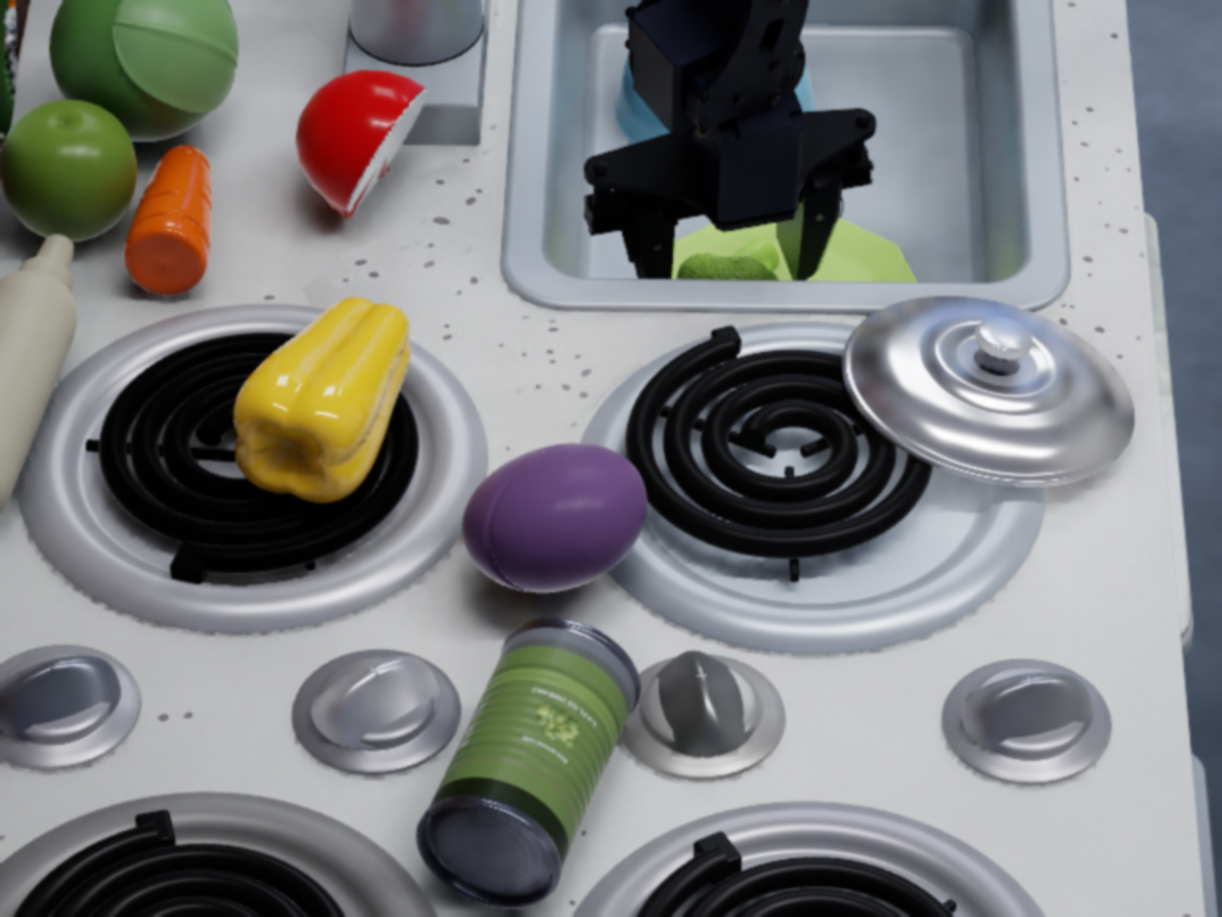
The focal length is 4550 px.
| the green can size along longest axis | 0.3 feet |
| estimated depth of the green can | 4.4 feet |
| the silver pot lid z-depth | 4.8 feet |
